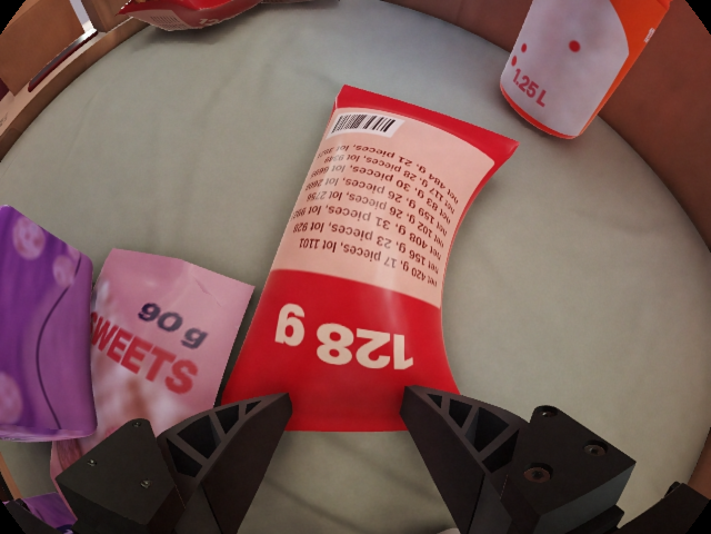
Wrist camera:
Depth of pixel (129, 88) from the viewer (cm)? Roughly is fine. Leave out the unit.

21

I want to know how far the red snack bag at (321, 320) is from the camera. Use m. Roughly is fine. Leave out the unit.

0.10

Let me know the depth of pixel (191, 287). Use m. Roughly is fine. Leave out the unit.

0.12

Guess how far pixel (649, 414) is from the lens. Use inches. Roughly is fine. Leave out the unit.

4

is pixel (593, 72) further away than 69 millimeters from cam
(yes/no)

Yes.

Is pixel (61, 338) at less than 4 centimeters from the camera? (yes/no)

No.

